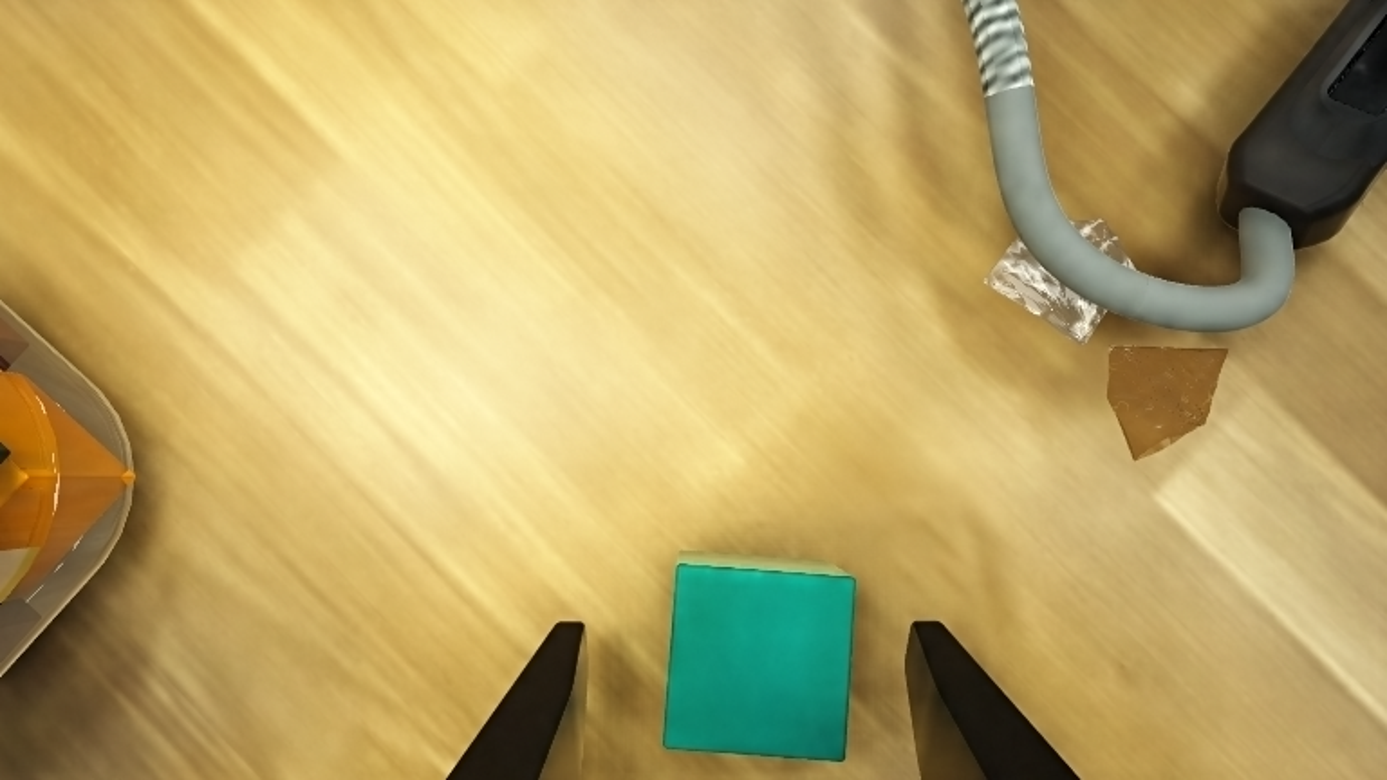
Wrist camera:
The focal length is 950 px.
Q1. Set the gripper width for the small green cube: how wide is it?
A1. 1.0 inches.

Q2. how far away is the small green cube from the camera in this shot
A2. 5.2 inches.

